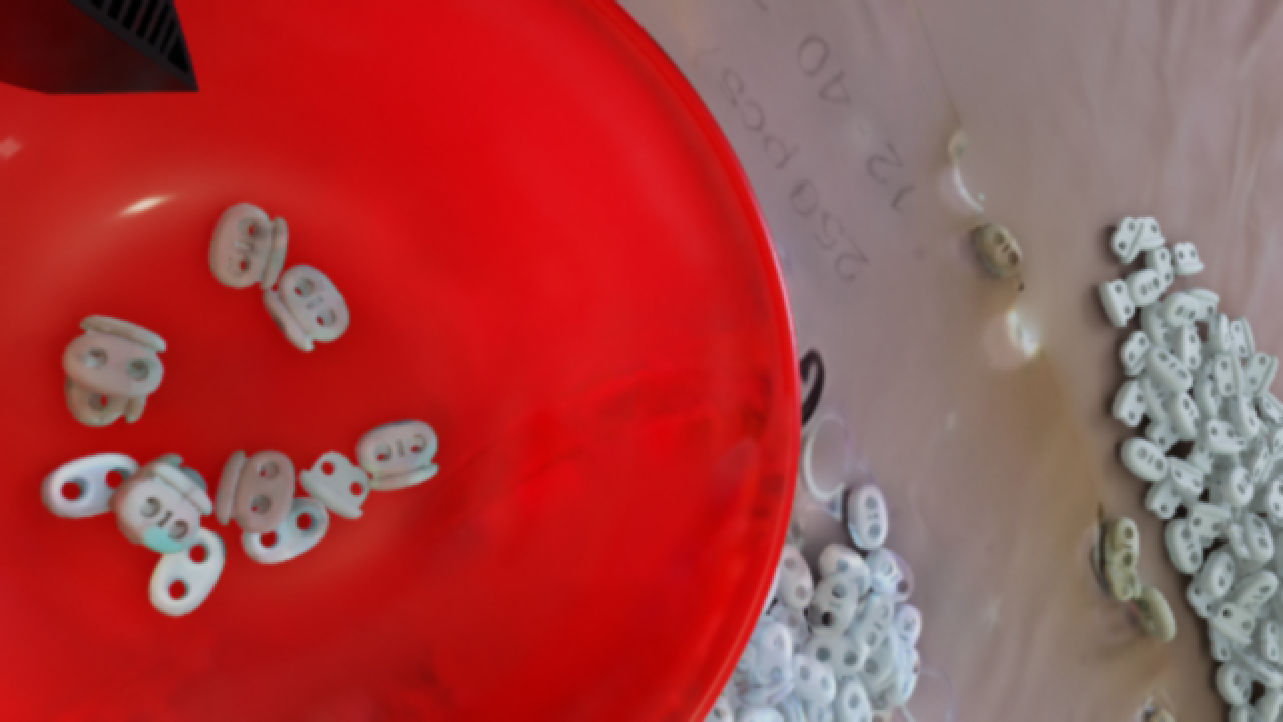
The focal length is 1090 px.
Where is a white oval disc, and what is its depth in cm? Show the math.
Location: (305, 540)
Opposite edges: (250, 557), (324, 508)
Size in pixels = sqrt((324 - 250)**2 + (557 - 508)**2) = 89 px
True size ~ 2.3 cm
Depth = focal length * true size / size in pixels = 1090 * 2.3 / 89 = 28.2 cm
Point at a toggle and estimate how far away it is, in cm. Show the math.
Location: (231, 253)
Opposite edges: (248, 204), (248, 284)
Size in pixels = 284 - 204 = 80 px
True size ~ 2.2 cm
Depth = focal length * true size / size in pixels = 1090 * 2.2 / 80 = 30.0 cm
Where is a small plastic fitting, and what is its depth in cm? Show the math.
Location: (319, 484)
Opposite edges: (312, 465), (362, 503)
Size in pixels = sqrt((362 - 312)**2 + (503 - 465)**2) = 63 px
True size ~ 1.7 cm
Depth = focal length * true size / size in pixels = 1090 * 1.7 / 63 = 29.4 cm
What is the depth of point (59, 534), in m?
0.274
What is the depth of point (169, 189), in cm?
29.2
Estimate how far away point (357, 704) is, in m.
0.294
